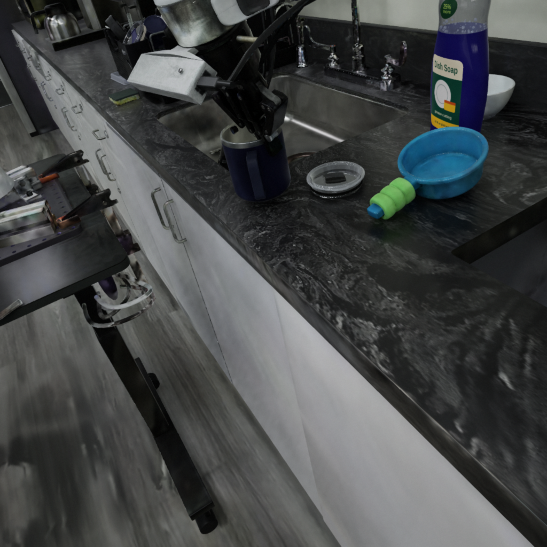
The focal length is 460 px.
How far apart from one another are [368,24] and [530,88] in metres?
0.450

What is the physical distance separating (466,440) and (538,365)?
106mm

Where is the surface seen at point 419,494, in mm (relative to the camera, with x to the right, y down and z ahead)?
(157, 238, 495)

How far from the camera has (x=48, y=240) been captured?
78.3cm

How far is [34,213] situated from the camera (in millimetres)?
768

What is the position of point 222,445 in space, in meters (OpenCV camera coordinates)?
(-0.154, 0.519, 1.386)

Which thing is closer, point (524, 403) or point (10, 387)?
point (524, 403)

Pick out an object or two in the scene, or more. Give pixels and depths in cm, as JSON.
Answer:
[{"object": "blue toy saucepan", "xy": [458, 155], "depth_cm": 67.5}, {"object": "clear lid", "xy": [328, 180], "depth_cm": 72.2}]

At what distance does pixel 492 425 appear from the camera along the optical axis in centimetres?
37.3

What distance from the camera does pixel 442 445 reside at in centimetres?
39.0

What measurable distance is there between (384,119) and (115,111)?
0.720 metres

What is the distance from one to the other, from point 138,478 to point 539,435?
1.251m

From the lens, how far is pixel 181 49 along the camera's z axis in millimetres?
508

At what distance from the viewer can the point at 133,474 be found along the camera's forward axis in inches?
53.62

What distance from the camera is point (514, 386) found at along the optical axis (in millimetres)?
397

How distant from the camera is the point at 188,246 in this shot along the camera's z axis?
105.7cm

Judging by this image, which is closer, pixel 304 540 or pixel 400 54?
pixel 400 54

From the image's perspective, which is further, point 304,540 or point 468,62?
point 304,540
